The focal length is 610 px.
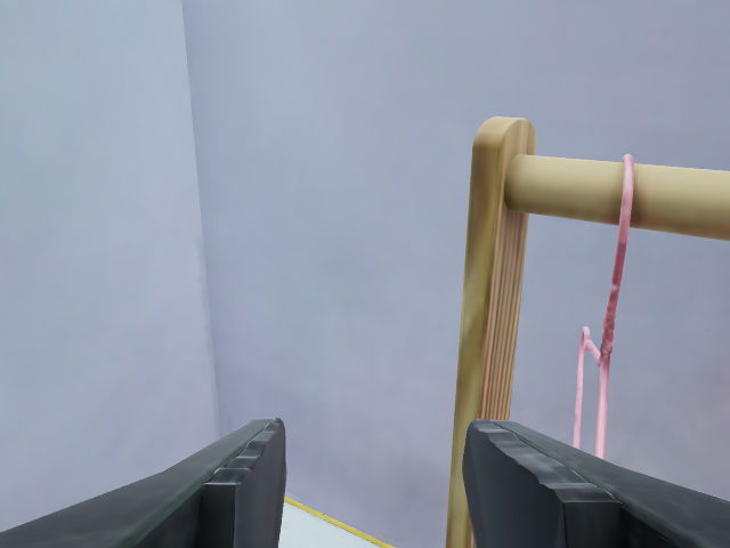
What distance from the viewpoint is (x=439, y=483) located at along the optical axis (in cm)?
73.3

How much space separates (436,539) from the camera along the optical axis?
756 millimetres

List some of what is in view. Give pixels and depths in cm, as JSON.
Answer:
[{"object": "pink hanger", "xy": [617, 272], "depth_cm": 29.1}]

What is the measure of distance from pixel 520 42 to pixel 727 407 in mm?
379

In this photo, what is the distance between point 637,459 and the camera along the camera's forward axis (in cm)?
60.5

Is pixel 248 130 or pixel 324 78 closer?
pixel 324 78

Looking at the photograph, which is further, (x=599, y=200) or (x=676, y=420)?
(x=676, y=420)

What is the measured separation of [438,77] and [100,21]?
14.60 inches

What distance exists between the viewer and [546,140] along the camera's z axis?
57.5cm

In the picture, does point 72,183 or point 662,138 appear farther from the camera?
point 72,183

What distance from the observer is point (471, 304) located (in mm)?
342

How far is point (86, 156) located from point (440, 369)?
456 millimetres

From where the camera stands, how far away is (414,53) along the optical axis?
62.0 centimetres

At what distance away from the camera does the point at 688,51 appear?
0.50 metres

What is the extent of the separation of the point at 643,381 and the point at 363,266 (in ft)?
1.04

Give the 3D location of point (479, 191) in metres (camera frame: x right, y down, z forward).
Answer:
(0.060, -0.043, 0.323)

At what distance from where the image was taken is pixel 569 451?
0.238 feet

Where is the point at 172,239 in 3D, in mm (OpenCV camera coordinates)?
(-247, -45, 788)
